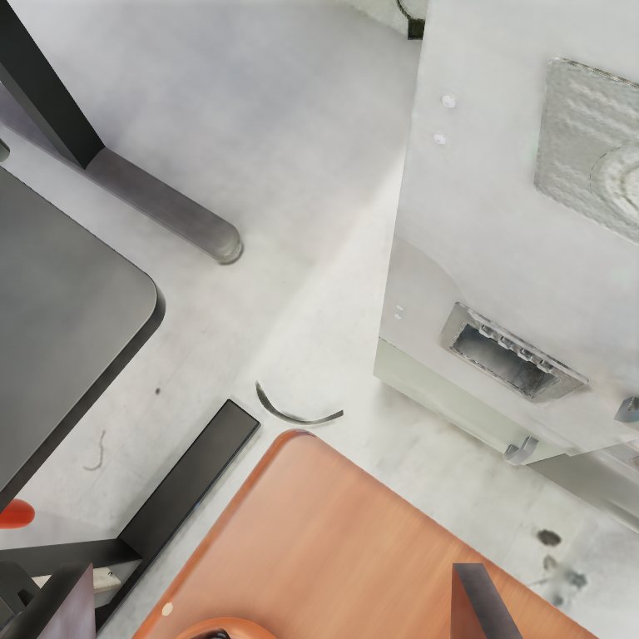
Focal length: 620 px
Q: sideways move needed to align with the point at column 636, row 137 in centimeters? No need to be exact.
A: Close to 14 cm to the right.
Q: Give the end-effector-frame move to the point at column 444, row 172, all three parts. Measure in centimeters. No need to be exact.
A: Move the gripper 8 cm to the right, 13 cm up and 21 cm forward.
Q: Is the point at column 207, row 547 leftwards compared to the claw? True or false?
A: true
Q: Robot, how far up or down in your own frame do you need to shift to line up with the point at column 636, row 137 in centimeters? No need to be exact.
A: About 13 cm up.
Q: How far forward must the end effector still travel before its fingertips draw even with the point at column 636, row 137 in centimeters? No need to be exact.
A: Still 10 cm.
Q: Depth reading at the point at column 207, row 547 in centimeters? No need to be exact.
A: Looks like 27 cm.
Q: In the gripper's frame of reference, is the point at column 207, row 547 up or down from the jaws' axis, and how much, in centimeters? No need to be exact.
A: The TCP, moving up or down in the end effector's frame to center on the point at column 207, row 547, needs to go 4 cm down.
